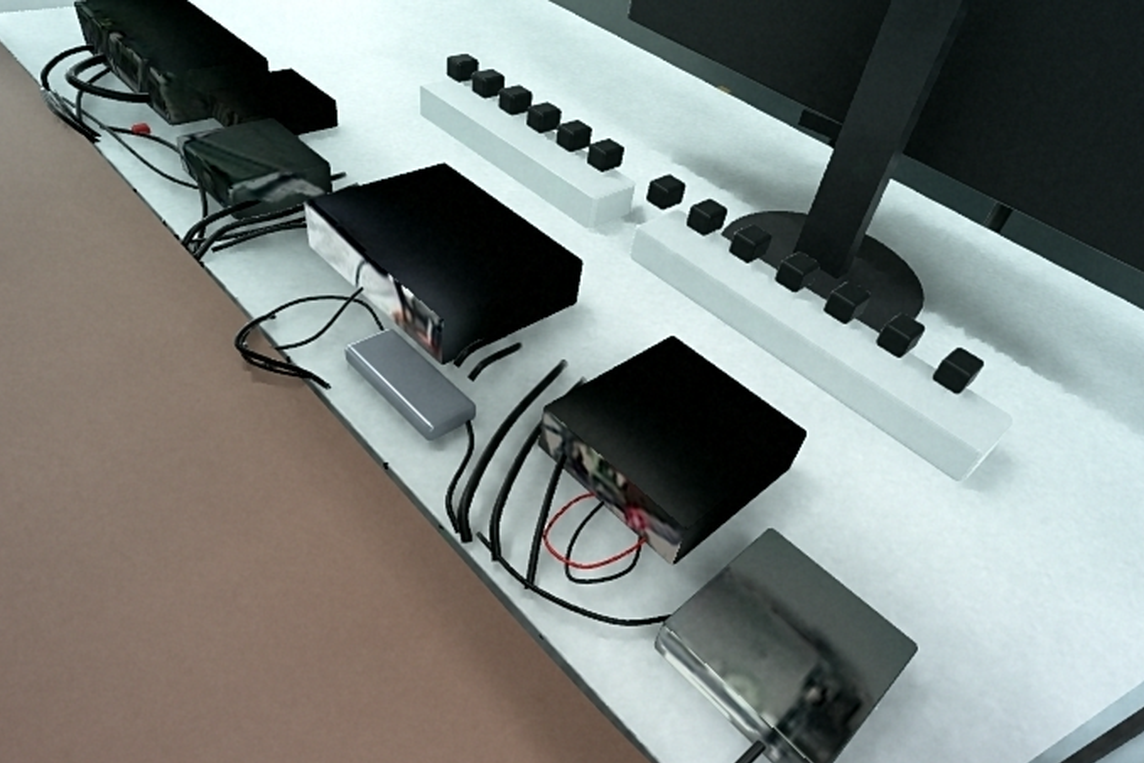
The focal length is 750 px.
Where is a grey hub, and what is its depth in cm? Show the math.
Location: (392, 373)
Edge pixels: (389, 403), (430, 363)
Apparent size = √((430 - 389)² + (403 - 363)²) = 57 px
Physical size ≈ 4.1 cm
Distance from the camera = focal length × physical size / apparent size = 750 × 4.1 / 57 = 53.9 cm
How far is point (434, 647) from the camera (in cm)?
38.9
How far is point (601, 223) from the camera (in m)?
0.722
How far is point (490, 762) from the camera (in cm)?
35.2
